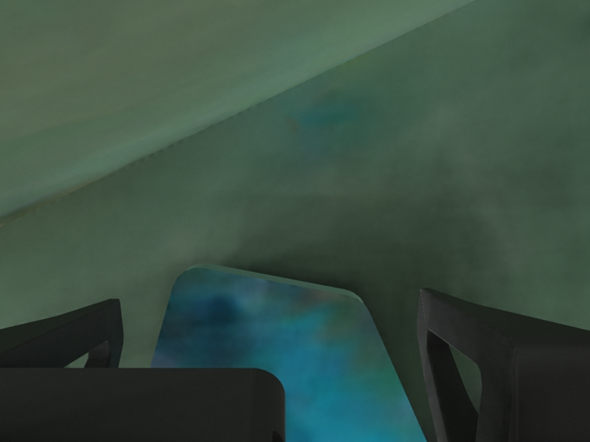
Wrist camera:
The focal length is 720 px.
camera range to the point at <154, 402> (inches): 4.8
point-to-point distance the point at <463, 418>–the point at <154, 402> (inches): 3.5
distance camera to the point at <114, 377> (inches): 5.0
which nearer the point at <486, 370> or the point at <427, 321>: point at <486, 370>
3D distance between the point at <469, 414> and the point at <114, 377> (inches): 3.7
estimated 3D distance, the point at <388, 404> to the point at <427, 321> (inches): 1.4
sensor-to-point at <388, 404> distance (inches): 8.4
